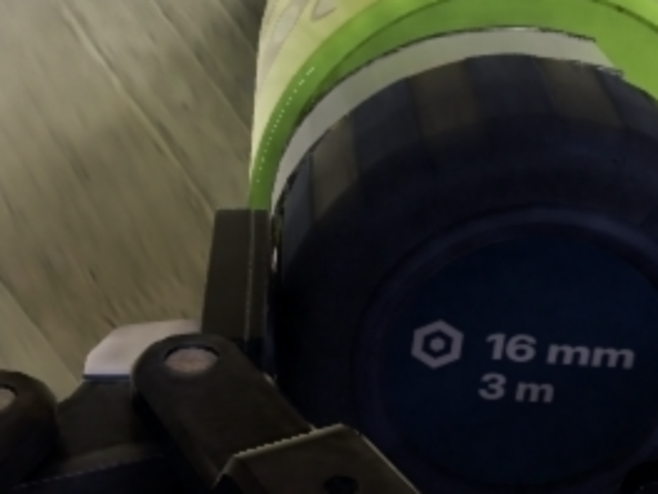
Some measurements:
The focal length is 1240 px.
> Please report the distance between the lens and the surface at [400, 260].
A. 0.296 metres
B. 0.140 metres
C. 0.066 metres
B
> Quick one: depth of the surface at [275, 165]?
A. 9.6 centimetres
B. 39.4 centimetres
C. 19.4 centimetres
C
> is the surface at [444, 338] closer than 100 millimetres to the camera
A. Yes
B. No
B
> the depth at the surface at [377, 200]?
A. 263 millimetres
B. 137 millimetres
B
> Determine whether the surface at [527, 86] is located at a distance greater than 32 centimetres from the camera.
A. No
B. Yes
A
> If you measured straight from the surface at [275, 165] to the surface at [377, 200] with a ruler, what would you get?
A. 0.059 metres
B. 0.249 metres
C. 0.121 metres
A
